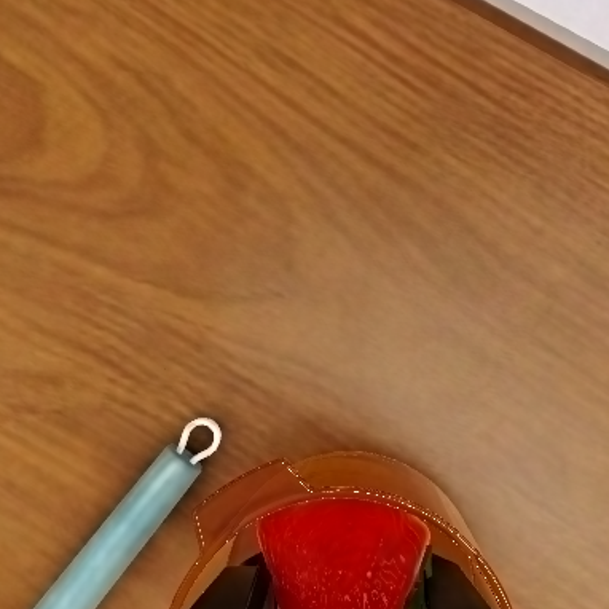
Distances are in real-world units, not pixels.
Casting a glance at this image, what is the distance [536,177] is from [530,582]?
127 mm

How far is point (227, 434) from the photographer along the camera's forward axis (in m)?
0.162

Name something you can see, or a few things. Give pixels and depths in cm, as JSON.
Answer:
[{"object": "white kitchen utensil", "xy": [115, 552], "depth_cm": 15.1}]

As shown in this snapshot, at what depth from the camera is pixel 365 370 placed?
0.506ft

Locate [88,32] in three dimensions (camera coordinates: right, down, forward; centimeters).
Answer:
(-7.3, -9.5, 16.7)

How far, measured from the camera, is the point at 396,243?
0.152 metres

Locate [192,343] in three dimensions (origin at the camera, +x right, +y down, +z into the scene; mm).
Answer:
(-35, 11, 163)

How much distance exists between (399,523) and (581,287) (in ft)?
0.300

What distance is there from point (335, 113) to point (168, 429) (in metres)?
0.117

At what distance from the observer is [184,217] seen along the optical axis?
0.534ft

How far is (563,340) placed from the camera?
14.4 cm

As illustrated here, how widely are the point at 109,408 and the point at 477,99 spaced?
15.8 cm

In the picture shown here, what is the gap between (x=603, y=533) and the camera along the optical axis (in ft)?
0.470

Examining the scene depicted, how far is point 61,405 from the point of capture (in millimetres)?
170

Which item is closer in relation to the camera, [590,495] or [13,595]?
[590,495]

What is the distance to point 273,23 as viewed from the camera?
0.157m
